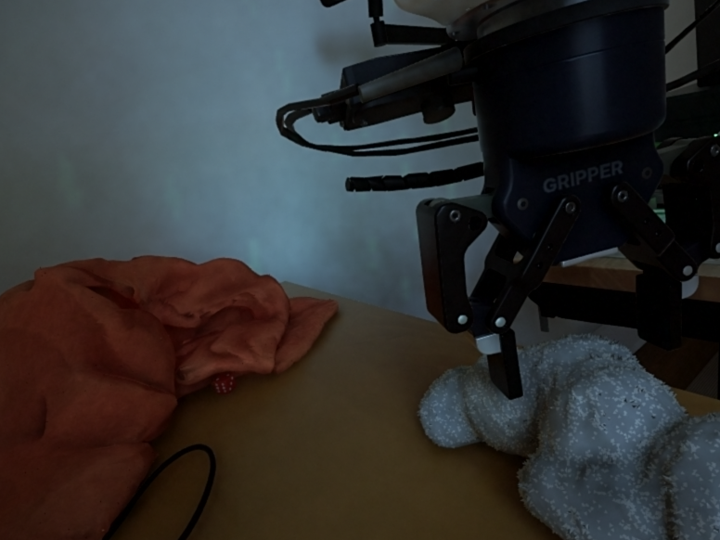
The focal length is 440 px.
In camera coordinates, the orange blanket @ (x=76, y=365) has a depth of 32.9 cm.
Measured from the camera, the point at (x=95, y=485) is 28.2 cm away.
Measured in 3D, the distance from the point at (x=143, y=537) to the orange blanket @ (x=76, y=365) is 14.1 cm.
Measured point to point, the point at (x=280, y=48) and the point at (x=100, y=215) are 41.2 cm apart.
In terms of distance to the camera, between the point at (x=280, y=48) and the point at (x=166, y=70) the larger belongs to the point at (x=280, y=48).
Straight-line distance, the point at (x=95, y=485) to the point at (x=33, y=93): 54.2 cm.
The distance from the camera to the point at (x=143, y=537) is 26.1 cm.
The estimated depth of the point at (x=100, y=215) from the camera is 63.2 cm.
